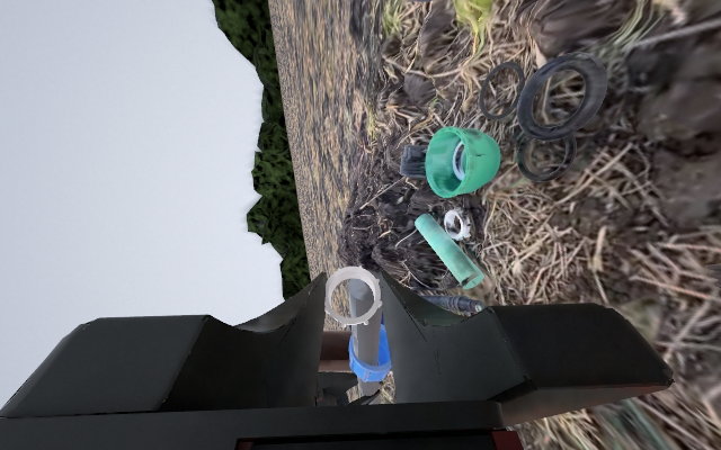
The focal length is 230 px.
Need depth of the dark seal ring @ (597, 74) from the camera. Report lengths in cm. Roughly is fine.
Measured from the camera, the dark seal ring @ (597, 74) is 13 centimetres away.

Estimate how far from the lens the black threaded adaptor @ (411, 161) is. Report lengths in cm. Roughly is fine.
The z-distance from the camera to the black threaded adaptor @ (411, 161) is 27 centimetres.

For the white grip ring @ (366, 277) and the green nut @ (480, 160), which is farther from the camera?
Between the white grip ring @ (366, 277) and the green nut @ (480, 160), the one lying at greater depth is the green nut.

Distance of point (357, 372) from the lens (cm)? Roughly is fine.
Point (357, 372) sits 25 centimetres from the camera.

Pick the nearer of point (419, 344) and point (450, 181).
The nearer to the camera, of point (419, 344) and point (450, 181), is point (419, 344).

Could you work out the distance between point (570, 140) and the white grip ring @ (366, 277) (cm)? Roughly is fine.
From point (570, 140) to the white grip ring @ (366, 277) it is 17 centimetres.

Where along the depth axis is point (601, 89), counting from the camera (cm)? Roughly is fine.
Along the camera's viewing axis, point (601, 89) is 14 centimetres out.

